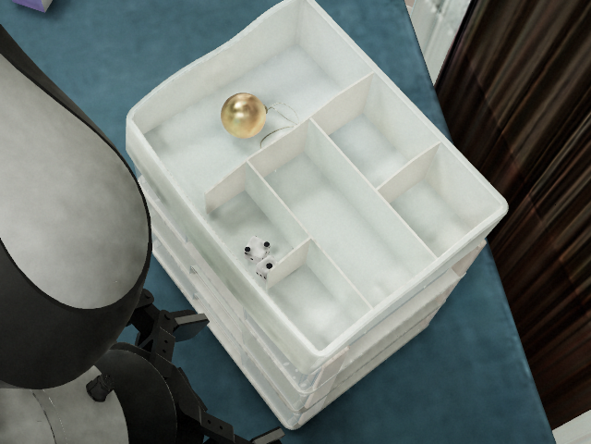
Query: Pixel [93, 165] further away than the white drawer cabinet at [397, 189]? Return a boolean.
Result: false
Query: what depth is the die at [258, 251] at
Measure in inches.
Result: Somewhere near 20.4 inches.
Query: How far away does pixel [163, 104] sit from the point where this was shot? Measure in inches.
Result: 21.7 inches from the camera.
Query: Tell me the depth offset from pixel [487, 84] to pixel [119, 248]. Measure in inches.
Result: About -29.5 inches.
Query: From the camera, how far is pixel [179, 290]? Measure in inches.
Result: 28.3 inches from the camera.
